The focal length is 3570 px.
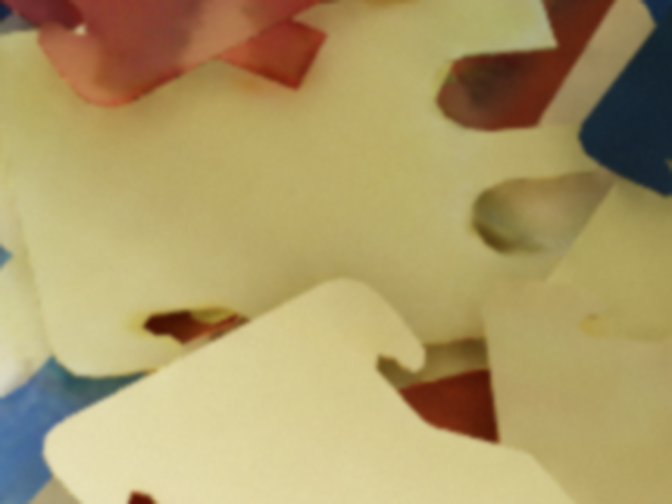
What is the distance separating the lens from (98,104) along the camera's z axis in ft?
1.541

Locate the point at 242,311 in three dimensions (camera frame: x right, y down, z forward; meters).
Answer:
(-0.012, 0.008, 0.461)

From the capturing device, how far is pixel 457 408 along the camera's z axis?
1.541 ft

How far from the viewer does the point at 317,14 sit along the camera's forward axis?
1.607 feet

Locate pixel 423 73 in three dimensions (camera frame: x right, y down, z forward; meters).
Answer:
(0.012, -0.024, 0.488)

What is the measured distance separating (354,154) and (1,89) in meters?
0.048

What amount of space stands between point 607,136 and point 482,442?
0.057m

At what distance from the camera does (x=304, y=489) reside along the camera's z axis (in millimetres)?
436

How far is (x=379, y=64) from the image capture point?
48.7 centimetres

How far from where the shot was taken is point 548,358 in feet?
1.510

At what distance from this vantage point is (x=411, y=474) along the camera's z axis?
0.442m

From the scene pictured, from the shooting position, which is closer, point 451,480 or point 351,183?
point 451,480

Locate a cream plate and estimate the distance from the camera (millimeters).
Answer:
[642, 464], 454 millimeters

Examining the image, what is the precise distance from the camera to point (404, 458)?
1.454ft

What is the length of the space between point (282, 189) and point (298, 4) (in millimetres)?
28

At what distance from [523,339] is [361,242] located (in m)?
0.026
